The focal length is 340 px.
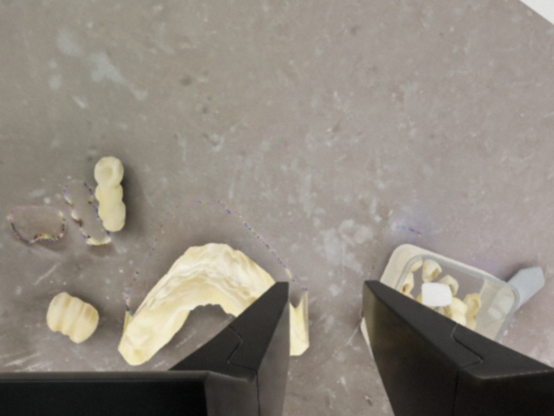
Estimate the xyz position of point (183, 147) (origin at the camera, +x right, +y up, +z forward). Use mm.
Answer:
(-36, 24, 134)

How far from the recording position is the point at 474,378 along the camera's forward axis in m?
0.051

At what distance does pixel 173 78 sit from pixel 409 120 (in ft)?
0.304

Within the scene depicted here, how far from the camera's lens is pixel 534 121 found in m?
0.138

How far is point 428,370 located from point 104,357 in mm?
143

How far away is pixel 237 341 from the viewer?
0.066 metres

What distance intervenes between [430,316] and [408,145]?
0.082 metres

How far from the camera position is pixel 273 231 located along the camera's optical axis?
0.470ft

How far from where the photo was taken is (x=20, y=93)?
127mm

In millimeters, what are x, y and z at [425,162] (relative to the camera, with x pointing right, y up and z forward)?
(61, 19, 140)

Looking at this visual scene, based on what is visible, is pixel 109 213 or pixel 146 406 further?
pixel 109 213

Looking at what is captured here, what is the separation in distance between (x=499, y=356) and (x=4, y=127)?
16.7 centimetres

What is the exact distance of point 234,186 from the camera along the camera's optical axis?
0.138 metres

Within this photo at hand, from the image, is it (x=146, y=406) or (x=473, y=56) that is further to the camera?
(x=473, y=56)

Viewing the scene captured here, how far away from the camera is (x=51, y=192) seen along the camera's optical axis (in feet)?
0.445

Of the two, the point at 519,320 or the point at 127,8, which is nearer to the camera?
the point at 127,8

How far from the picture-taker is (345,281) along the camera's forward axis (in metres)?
0.150
